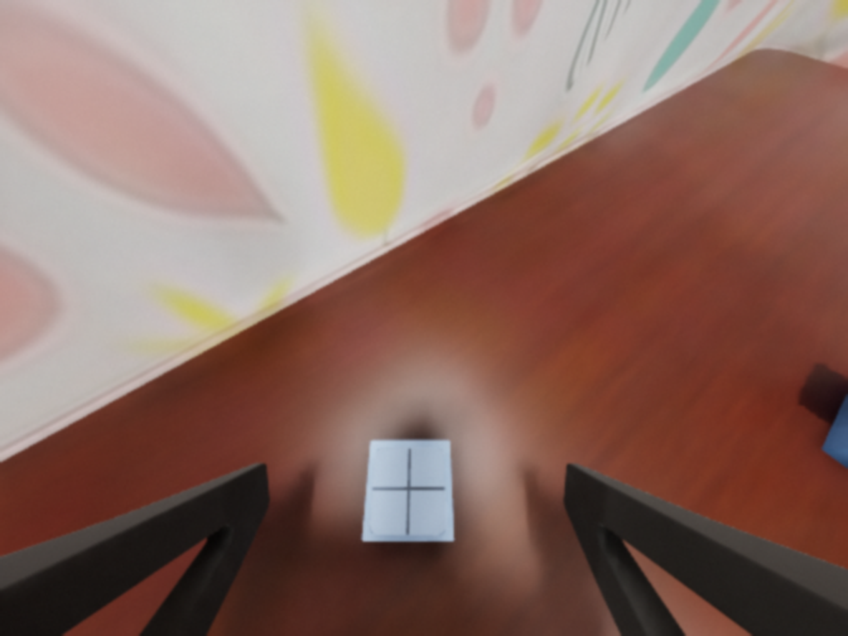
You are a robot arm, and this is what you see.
How far sideways, vertically and forward or back is the surface at column 729, row 280 from the tool tip (m)? Use signs: + is right and up and forward.
+0.197, +0.061, +0.097

How far sideways, vertically and forward or back is the surface at column 668, row 255 from the tool tip (m)? Count right and up and forward as positive.
+0.167, +0.078, +0.108

Find: distance between gripper tips and the light blue square brick seen at column 409, row 477. Use m.
0.018

I need to line up with the surface at column 611, row 438. How far sideways (m)? Count right as positive.
+0.091

